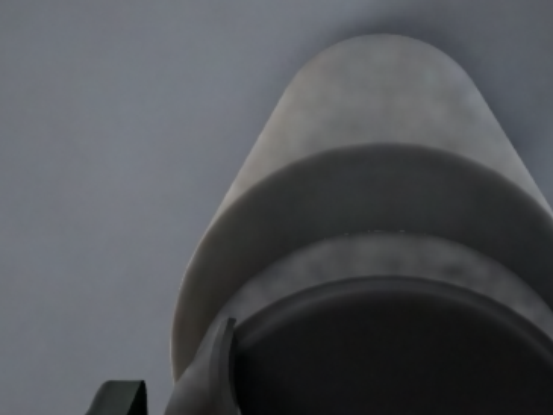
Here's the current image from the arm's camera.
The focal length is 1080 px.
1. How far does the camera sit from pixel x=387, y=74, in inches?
10.1 inches
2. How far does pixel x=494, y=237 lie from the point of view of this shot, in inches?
6.4 inches
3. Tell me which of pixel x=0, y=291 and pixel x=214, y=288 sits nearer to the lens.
pixel x=214, y=288
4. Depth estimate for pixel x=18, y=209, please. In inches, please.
15.3 inches
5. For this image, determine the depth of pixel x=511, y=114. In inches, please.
14.4 inches
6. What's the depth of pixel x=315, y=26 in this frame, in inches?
14.3 inches
